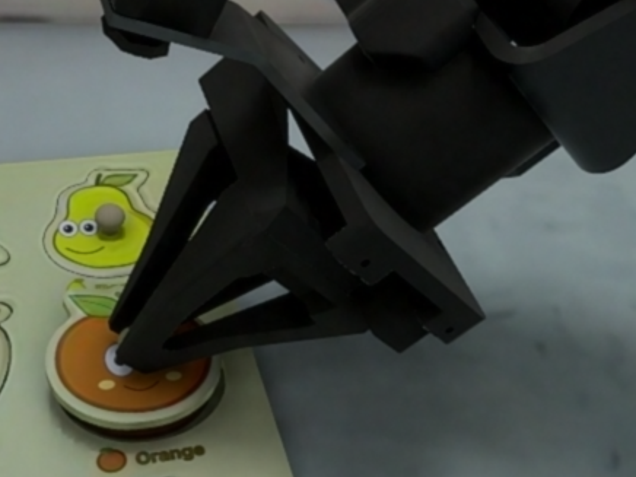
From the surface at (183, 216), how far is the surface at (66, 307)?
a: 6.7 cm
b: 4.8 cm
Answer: a: 6.7 cm
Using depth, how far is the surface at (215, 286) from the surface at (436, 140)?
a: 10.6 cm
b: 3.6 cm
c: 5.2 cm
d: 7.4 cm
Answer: d: 7.4 cm
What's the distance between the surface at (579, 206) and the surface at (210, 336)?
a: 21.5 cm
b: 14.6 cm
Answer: a: 21.5 cm
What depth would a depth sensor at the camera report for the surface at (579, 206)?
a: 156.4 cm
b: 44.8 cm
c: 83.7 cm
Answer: b: 44.8 cm
